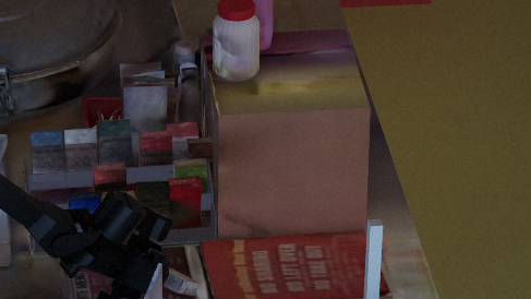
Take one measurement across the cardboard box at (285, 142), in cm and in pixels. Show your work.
Real size ≈ 36.4 cm
Opposite edges: (281, 31), (290, 234)
Size in the image = sqrt((290 - 281)^2 + (234 - 31)^2) = 203 px
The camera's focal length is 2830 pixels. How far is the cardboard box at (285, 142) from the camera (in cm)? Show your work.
Distance = focal length * real size / size in the image = 2830 * 36.4 / 203 = 507.4 cm
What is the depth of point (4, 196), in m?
4.241
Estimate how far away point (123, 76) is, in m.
4.795
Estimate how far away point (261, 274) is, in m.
4.636
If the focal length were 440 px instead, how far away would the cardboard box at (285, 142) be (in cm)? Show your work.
Distance = focal length * real size / size in the image = 440 * 36.4 / 203 = 78.9 cm
